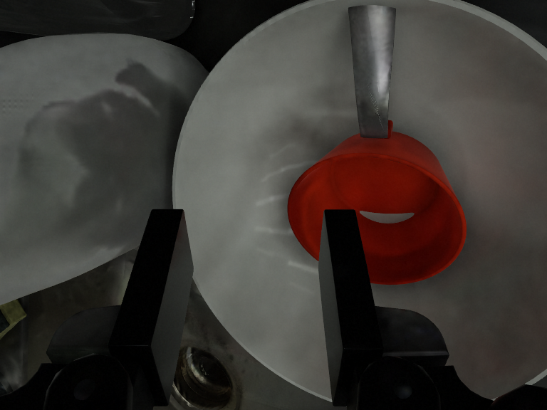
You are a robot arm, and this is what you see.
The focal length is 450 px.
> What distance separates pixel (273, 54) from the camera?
187 millimeters
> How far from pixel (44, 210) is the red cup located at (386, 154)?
132 millimeters
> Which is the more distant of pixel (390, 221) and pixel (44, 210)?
pixel (390, 221)
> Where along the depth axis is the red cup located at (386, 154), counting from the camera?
178 millimeters
